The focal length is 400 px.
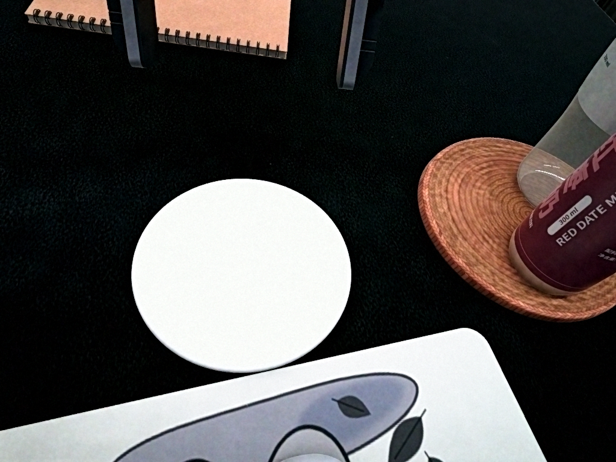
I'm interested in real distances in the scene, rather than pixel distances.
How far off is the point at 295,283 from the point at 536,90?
331mm

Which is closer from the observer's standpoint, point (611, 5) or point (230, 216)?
point (230, 216)

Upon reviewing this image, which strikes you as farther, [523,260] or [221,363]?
[523,260]

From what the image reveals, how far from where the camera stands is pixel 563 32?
47.6 cm

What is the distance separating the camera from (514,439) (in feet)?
0.675

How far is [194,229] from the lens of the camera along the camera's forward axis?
0.789ft

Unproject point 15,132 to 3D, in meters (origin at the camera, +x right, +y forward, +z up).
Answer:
(-0.194, 0.267, 0.065)

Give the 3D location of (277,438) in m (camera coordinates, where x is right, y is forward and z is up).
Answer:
(-0.015, 0.189, -0.097)

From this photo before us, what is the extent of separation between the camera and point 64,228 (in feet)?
0.769

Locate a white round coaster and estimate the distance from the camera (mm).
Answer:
(239, 301), 220 mm

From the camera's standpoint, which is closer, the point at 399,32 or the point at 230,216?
the point at 230,216

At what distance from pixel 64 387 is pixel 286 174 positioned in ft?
0.585

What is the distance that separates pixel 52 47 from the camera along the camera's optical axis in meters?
0.318

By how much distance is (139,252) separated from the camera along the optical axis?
226 mm

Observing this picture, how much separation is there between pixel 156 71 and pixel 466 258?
27.4 centimetres

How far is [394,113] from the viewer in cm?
34.1

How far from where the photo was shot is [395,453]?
193 mm

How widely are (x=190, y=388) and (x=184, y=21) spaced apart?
306 mm
